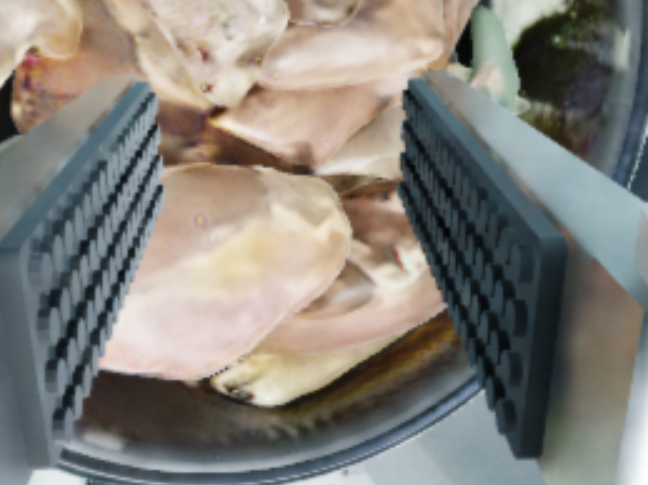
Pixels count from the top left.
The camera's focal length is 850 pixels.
- Which is closer to the camera if you compare pixel [93, 61] and pixel [384, 458]?
- Pixel [93, 61].
- What's the additional depth of the raw meat joint at [211, 21] compared with pixel [21, 331], in centimetres?
- 18.6 cm.
- Distance from camera: which is greater, pixel [349, 476] or pixel [511, 76]?
- Pixel [349, 476].
- I need to know: is the pale yellow meat at [298, 371] over 80 cm from the camera?
- No.
- Say the depth of pixel [351, 293]. Use centimetres.
- 29.2 cm.
